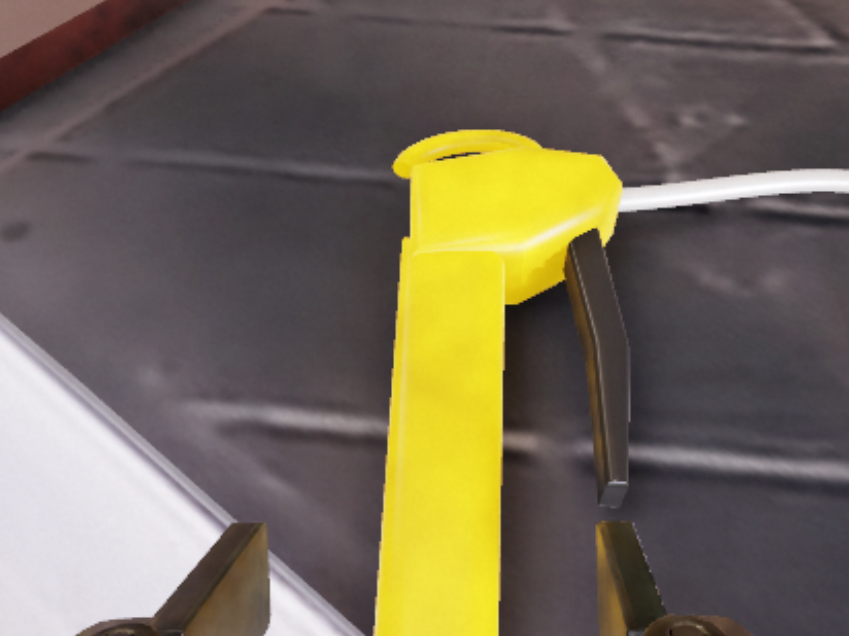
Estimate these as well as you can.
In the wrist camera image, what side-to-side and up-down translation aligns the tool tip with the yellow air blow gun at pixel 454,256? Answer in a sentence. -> Adjust 0.0 cm right and 5.6 cm up.
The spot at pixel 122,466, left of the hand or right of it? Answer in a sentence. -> That's left.
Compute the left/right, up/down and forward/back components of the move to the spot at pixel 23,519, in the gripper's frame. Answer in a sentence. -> The gripper should go 12.7 cm left, 2.3 cm down and 6.4 cm forward.
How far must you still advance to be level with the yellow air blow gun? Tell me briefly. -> 5.0 cm ahead.
